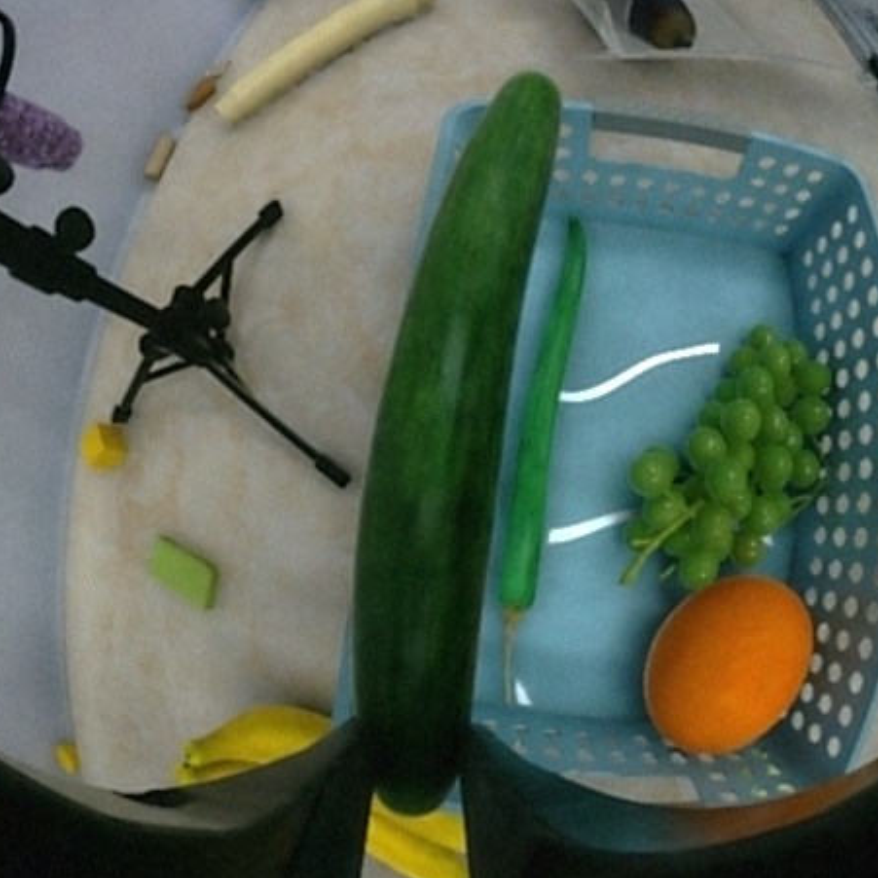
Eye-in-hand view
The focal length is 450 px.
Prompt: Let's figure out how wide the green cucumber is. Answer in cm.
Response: Close to 2.9 centimeters.

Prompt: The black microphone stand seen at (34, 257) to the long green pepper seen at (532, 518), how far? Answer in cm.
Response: Approximately 23.6 centimeters.

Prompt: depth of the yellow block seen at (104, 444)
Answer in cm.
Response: The camera is 26.0 centimeters from the yellow block seen at (104, 444).

